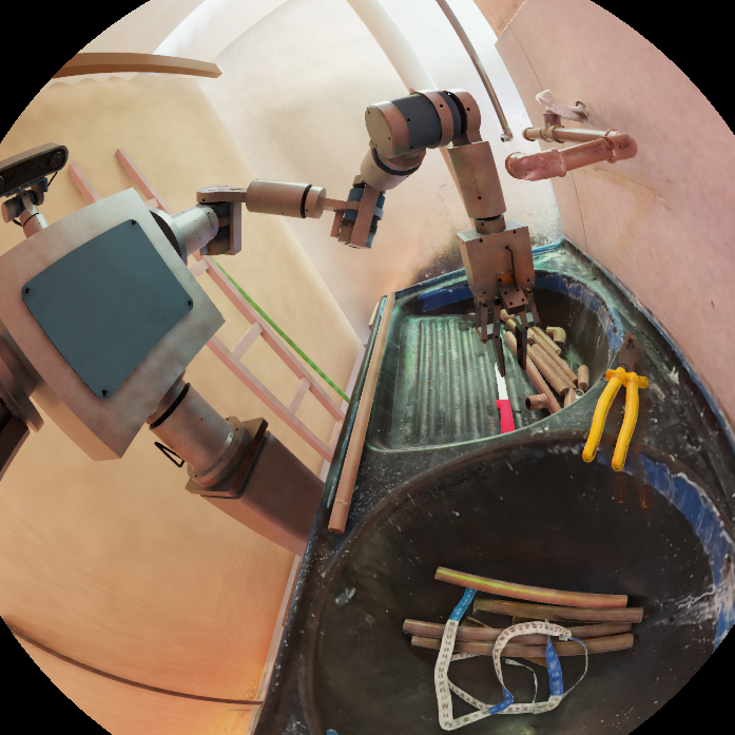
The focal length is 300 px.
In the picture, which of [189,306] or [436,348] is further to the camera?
[436,348]

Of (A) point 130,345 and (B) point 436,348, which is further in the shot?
(B) point 436,348

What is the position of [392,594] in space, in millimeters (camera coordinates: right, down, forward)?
(34, 304, 326)

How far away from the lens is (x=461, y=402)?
49.1cm

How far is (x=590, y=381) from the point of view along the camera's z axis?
436 mm

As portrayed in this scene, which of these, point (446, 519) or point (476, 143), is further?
point (446, 519)

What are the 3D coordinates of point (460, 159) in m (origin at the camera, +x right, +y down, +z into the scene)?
(0.094, -0.215, 0.251)

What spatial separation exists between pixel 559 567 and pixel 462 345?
454 mm

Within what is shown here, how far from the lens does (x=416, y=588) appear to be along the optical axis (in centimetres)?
34.0

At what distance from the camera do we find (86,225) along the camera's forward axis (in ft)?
0.776

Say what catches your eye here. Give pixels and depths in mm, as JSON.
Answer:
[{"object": "brown length", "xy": [521, 611], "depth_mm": 267}, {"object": "thin pipe", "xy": [476, 61], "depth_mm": 468}, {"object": "long brown pipe", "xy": [345, 478], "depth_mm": 368}, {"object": "pipe assembly", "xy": [594, 151], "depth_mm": 155}, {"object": "pink ladder", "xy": [236, 368], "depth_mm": 975}]

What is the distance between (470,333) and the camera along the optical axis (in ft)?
2.069

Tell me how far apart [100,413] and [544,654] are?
58.3 centimetres

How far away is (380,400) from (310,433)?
0.733 m

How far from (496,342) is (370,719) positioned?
52.3 centimetres

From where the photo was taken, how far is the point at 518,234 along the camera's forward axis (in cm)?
29.4

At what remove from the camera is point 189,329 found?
376mm

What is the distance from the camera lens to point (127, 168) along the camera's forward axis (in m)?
0.755
